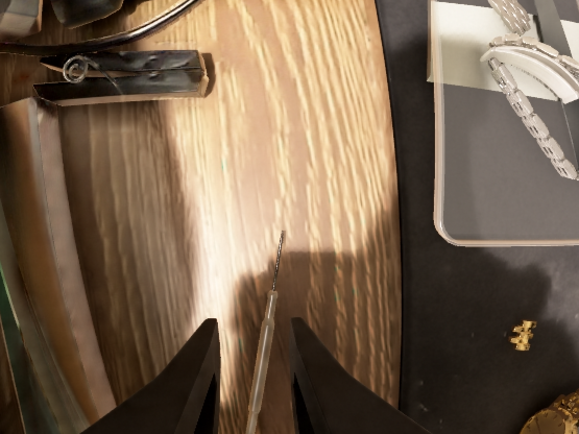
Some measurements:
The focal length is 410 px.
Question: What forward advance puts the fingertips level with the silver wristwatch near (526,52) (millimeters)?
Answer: Approximately 30 millimeters.

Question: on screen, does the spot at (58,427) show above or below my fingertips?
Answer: Below.

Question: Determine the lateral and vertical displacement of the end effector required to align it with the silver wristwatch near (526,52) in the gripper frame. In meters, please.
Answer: Right by 0.085 meters and up by 0.075 meters.

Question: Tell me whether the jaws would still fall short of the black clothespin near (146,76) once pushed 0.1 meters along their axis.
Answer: No.

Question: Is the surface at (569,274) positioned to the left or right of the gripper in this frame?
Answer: Right.

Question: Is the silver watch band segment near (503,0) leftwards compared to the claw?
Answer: No.

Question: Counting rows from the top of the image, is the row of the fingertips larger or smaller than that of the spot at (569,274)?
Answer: Larger.

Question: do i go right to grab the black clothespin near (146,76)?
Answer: No.

